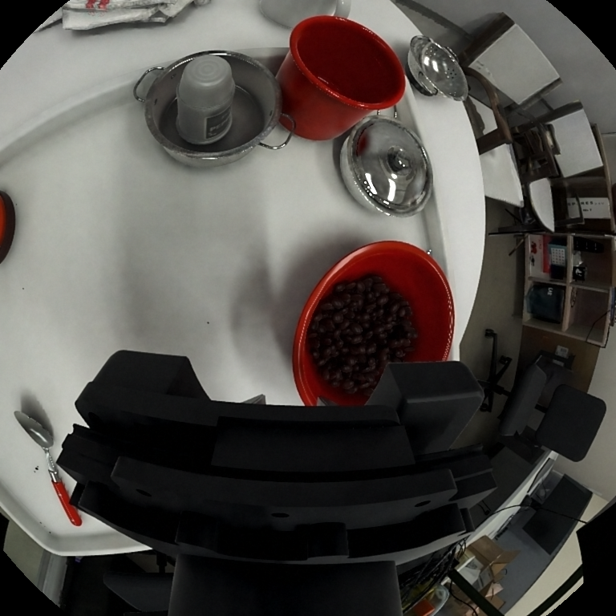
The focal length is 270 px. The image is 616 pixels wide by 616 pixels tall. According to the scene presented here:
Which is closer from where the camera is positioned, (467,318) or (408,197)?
(408,197)

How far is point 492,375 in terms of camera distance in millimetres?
1442

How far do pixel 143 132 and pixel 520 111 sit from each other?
4.698 ft

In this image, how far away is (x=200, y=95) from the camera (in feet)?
0.371

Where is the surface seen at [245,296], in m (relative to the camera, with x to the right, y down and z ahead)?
(-0.051, -0.009, 0.212)

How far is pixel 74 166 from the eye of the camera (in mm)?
136

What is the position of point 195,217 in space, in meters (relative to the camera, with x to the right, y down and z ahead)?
(-0.087, -0.069, 0.186)

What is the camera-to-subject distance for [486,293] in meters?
1.461

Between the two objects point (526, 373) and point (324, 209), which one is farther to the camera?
point (526, 373)

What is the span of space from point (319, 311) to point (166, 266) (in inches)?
5.23

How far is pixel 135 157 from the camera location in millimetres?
157

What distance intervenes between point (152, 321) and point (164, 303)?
0.017 meters

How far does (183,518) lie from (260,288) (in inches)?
7.65

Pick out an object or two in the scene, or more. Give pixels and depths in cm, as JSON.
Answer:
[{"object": "black chair", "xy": [569, 405], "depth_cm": 105.2}, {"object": "small steel pot", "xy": [257, 79], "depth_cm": 15.4}, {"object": "steel colander", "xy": [423, 74], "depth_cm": 19.5}, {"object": "red mug", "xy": [338, 59], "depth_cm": 16.2}]

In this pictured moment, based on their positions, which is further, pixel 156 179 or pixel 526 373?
pixel 526 373

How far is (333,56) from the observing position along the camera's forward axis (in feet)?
0.521

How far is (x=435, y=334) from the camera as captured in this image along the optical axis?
245mm

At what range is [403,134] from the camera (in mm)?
201
